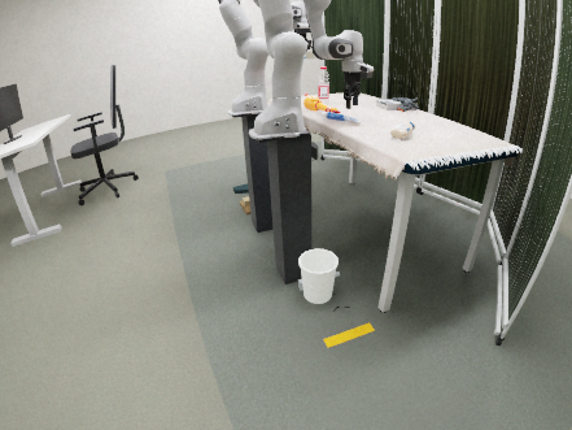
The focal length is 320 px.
Which sits closer to the camera, the spot at pixel column 199, row 211 or the orange rubber chicken at column 314, row 104, in this frame?
Between the spot at pixel column 199, row 211 and the orange rubber chicken at column 314, row 104, the one that comes first in depth is the orange rubber chicken at column 314, row 104.

Range to the spot at pixel column 145, row 404 (m)? A rough figure will do.
The camera is separated from the spot at pixel column 145, row 404 by 1.0 metres.

Give me the depth of the spot at pixel column 319, row 159. (in m) A rough figure will do.
In camera coordinates, the spot at pixel column 319, row 159 has a depth of 3.0 metres.

Can you tell how much farther the camera is from the spot at pixel column 494, row 39 than from the spot at pixel column 202, row 368 (m)? A rough figure will do.
In this image, the spot at pixel column 494, row 39 is behind the spot at pixel column 202, row 368 by roughly 0.3 metres.

Along the optical axis, what's the offset from the spot at pixel column 38, row 369 to the clear plastic bottle at column 322, row 82 (m)? A rough figure will do.
Seen from the camera, the clear plastic bottle at column 322, row 82 lies further off than the spot at pixel column 38, row 369 by about 0.6 metres.

The spot at pixel column 448, row 385: less than 0.75 metres from camera? (yes/no)
no

